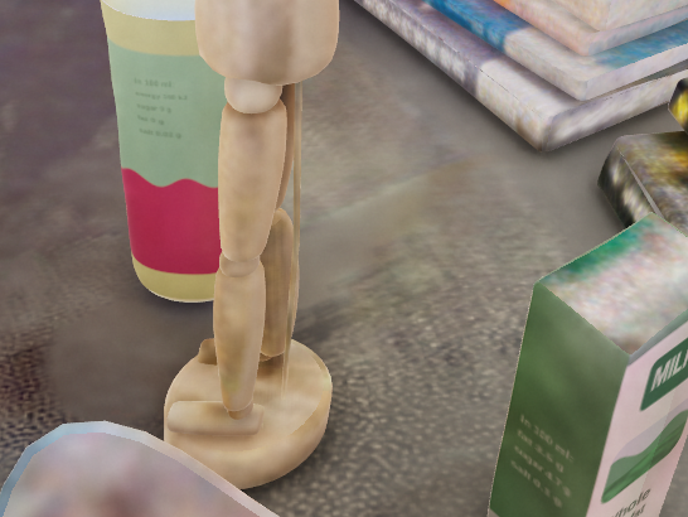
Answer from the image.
What margin of depth does the point at (466, 202) have over the green drink carton at pixel (572, 474)? Reply in plain English. Answer: 217 millimeters more distance.
Range to the orange book at pixel (538, 5)? Reply in plain English. Answer: The orange book at pixel (538, 5) sits about 615 millimeters away.
In terms of distance to the camera, which is greater: the point at (271, 283) or the point at (531, 143)? Reply in plain English. Answer: The point at (531, 143) is farther.
What is the depth value of the point at (403, 151)? Reply in plain English. Answer: Maybe 598 millimeters.
Between the point at (72, 390) and the point at (607, 122), which is at greater depth? Reply in plain English. Answer: The point at (607, 122), by depth.
